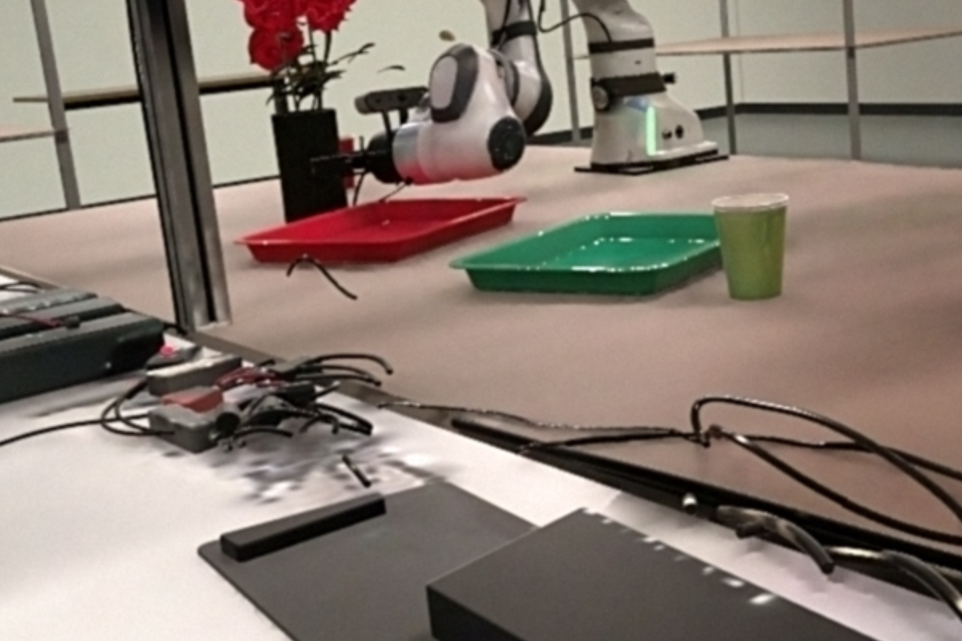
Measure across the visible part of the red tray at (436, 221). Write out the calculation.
Physical span ≈ 32.4 cm
Edge pixels: (242, 235), (496, 228)
Apparent span = √((496 - 242)² + (235 - 228)²) = 254 px
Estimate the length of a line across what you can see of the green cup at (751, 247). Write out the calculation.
Physical span ≈ 6.0 cm
Edge pixels: (719, 247), (783, 247)
Apparent span = 783 - 719 = 64 px
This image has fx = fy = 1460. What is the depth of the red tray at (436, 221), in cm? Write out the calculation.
Distance = focal length · physical span / apparent span = 1460 · 32.4 / 254 = 186.2 cm
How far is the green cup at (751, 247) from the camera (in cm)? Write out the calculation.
Distance = focal length · physical span / apparent span = 1460 · 6.0 / 64 = 136.9 cm
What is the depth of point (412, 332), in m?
1.36
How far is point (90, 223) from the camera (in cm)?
235.4
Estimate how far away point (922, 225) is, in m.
1.69
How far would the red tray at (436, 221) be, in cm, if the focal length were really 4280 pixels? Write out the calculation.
Distance = focal length · physical span / apparent span = 4280 · 32.4 / 254 = 546.0 cm
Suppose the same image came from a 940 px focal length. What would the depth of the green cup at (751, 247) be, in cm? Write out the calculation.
Distance = focal length · physical span / apparent span = 940 · 6.0 / 64 = 88.1 cm
